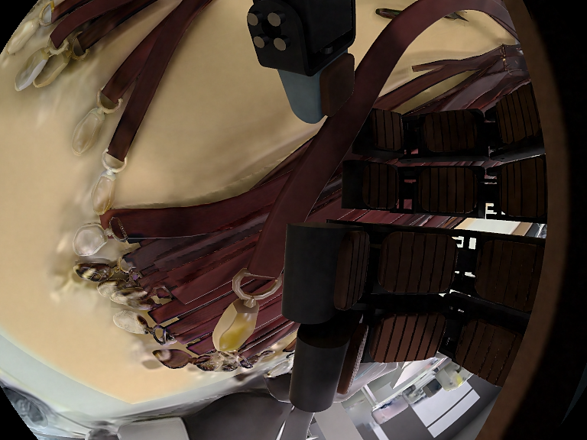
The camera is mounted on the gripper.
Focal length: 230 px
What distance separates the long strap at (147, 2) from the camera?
80 millimeters
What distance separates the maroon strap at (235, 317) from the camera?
93 millimeters
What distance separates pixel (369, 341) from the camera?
62 millimeters
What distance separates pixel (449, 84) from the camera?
210 millimeters
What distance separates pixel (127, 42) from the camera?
95 millimeters
